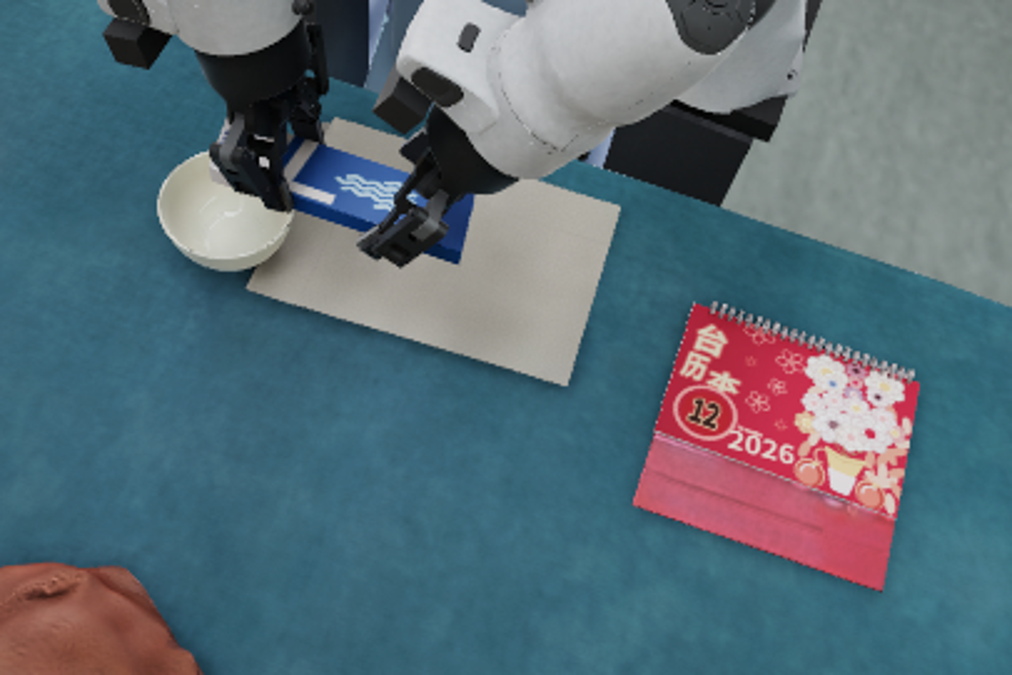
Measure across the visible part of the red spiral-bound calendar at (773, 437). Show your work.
True size ≈ 21.7 cm
Opposite edges: (663, 401), (901, 481)
Apparent size = √((901 − 663)² + (481 − 401)²) = 251 px
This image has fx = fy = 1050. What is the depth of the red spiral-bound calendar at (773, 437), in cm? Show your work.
Depth = focal length × true size ÷ apparent size = 1050 × 21.7 ÷ 251 = 90.8 cm
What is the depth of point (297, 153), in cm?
81.7
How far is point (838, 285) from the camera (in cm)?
101.2
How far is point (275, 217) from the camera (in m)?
0.96
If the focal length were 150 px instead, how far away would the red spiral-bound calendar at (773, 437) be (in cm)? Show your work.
Depth = focal length × true size ÷ apparent size = 150 × 21.7 ÷ 251 = 13.0 cm
